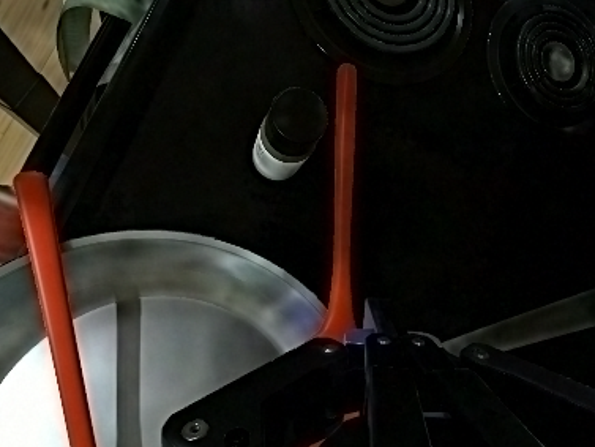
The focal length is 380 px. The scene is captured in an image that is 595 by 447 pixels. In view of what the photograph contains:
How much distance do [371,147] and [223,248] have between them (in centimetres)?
18.2

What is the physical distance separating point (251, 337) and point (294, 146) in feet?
0.498

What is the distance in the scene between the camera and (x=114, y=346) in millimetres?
274

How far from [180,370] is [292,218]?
5.89 inches

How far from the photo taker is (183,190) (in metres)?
0.317

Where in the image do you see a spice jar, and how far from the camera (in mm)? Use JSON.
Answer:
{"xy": [281, 138], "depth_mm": 245}

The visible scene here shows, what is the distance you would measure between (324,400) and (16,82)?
815 mm

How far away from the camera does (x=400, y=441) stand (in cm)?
7.3

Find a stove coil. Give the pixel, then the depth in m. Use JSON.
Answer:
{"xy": [576, 30], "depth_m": 0.427}

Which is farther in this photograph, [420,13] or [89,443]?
[420,13]

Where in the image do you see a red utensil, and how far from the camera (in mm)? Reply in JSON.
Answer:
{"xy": [340, 283], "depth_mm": 265}

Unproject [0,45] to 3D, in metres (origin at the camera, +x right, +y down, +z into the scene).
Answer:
(-0.458, -0.275, 0.615)

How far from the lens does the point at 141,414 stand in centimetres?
27.1

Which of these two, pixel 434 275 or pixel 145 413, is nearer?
pixel 145 413

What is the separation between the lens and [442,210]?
367mm

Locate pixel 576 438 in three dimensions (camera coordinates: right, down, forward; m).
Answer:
(0.080, 0.061, 0.102)

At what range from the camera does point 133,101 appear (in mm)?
312

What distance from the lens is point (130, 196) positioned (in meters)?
0.307

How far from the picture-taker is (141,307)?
0.282 m
